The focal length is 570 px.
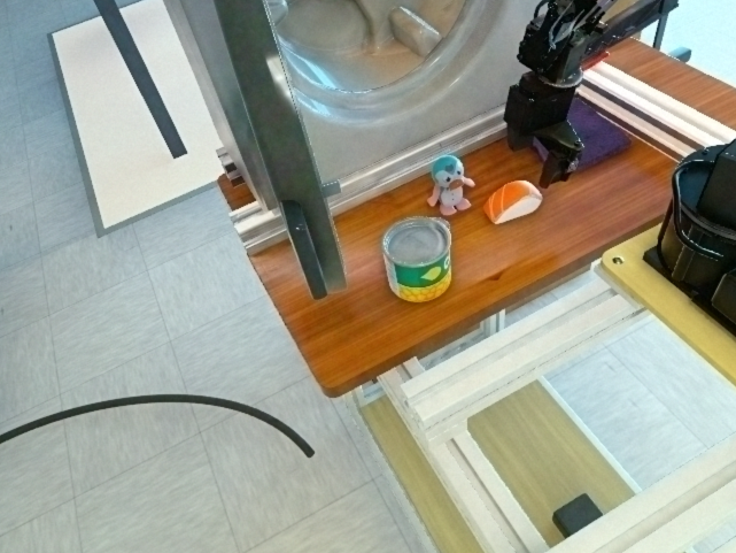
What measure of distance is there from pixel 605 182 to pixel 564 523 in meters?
0.596

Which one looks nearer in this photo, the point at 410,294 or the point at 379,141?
the point at 410,294

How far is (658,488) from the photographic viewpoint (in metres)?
0.383

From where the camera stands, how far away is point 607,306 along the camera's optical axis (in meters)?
0.480

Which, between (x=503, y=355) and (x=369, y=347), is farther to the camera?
(x=369, y=347)

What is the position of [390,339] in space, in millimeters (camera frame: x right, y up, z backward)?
(22, -60, -537)

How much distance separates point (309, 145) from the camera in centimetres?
30.0

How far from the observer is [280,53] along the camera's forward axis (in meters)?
0.290

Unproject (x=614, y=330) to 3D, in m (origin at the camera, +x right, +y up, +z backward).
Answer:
(0.213, -0.047, -0.496)

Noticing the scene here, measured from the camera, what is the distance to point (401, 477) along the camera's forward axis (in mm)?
1064

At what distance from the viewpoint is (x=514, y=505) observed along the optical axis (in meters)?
0.444

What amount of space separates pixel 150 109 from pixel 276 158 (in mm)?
1837

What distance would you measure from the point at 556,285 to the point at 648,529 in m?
1.111

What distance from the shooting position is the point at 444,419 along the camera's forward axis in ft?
1.533

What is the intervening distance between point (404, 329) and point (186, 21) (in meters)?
0.329

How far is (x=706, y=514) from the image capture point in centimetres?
36.9

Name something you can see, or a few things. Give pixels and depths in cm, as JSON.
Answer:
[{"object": "washing machine door", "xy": [294, 169], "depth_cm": 29.3}, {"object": "orange salmon sushi toy", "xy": [523, 204], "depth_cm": 60.0}]

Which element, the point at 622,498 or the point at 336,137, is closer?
the point at 336,137
